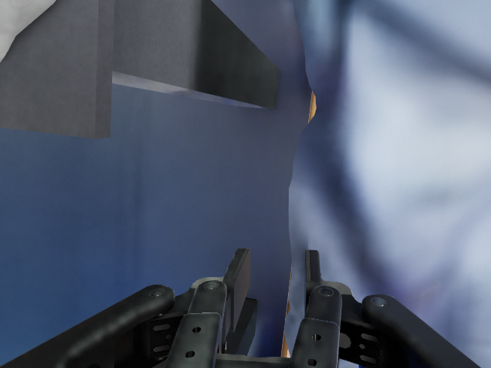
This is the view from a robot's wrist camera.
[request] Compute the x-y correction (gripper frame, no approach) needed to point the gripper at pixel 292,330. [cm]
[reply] In the gripper frame, pointing the fingers straight at pixel 292,330 calls for a shift of 0.8 cm to the right and 4.3 cm down.
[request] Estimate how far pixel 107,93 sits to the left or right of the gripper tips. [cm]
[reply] The lateral shift required before the jaws line up with pixel 107,93 is 10.5 cm to the left.
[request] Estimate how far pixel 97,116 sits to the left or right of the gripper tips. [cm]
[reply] The lateral shift required before the jaws line up with pixel 97,116 is 10.7 cm to the left.
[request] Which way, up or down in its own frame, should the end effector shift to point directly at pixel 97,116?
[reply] To aim directly at pixel 97,116, the end effector must shift, in its own frame, up.
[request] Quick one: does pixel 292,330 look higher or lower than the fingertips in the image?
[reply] In the image, pixel 292,330 appears lower than the fingertips.
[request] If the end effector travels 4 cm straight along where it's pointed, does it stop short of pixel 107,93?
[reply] No.
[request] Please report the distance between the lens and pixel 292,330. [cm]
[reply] The distance from the camera to pixel 292,330 is 17.1 cm.
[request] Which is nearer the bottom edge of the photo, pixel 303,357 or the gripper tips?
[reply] Pixel 303,357 is closer to the bottom edge than the gripper tips.
